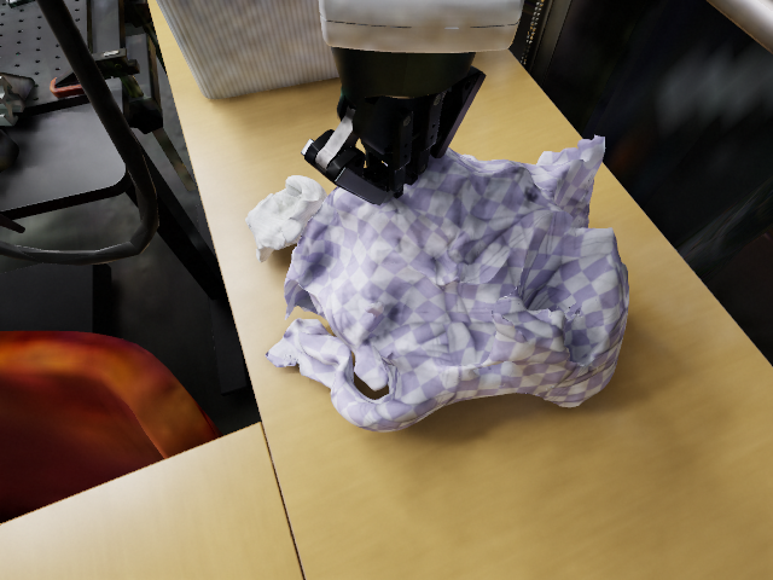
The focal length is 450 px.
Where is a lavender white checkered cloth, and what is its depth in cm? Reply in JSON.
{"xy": [490, 301], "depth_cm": 31.5}
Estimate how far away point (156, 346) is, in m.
1.24
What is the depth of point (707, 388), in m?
0.42
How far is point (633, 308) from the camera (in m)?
0.46
